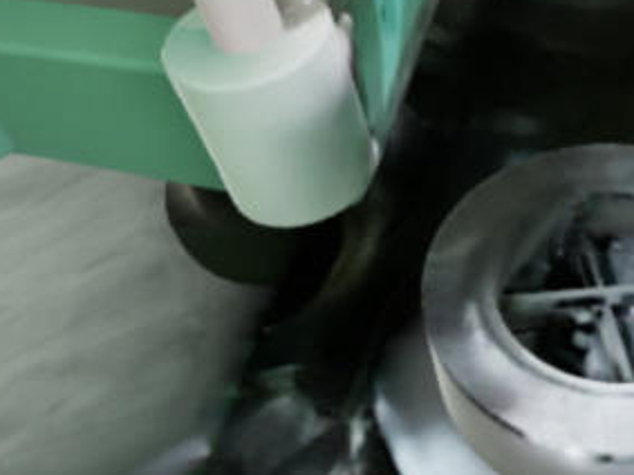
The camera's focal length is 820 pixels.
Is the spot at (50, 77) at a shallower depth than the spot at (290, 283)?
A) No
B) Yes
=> B
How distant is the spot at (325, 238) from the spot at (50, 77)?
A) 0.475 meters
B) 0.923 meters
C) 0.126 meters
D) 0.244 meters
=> A
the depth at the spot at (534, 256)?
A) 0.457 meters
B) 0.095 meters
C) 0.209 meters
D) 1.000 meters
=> D
